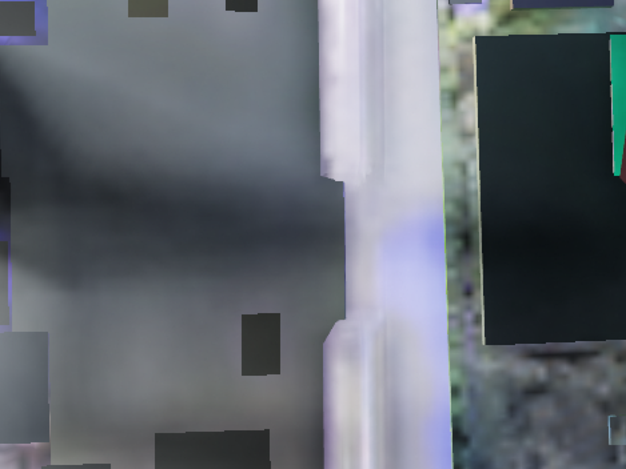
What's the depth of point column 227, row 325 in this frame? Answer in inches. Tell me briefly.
5 inches from the camera.
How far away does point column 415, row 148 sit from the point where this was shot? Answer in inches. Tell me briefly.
The depth is 5 inches.
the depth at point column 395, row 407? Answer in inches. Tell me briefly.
5 inches.
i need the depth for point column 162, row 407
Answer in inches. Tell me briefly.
It's 5 inches away.
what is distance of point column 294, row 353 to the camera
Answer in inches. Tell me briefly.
Around 5 inches.
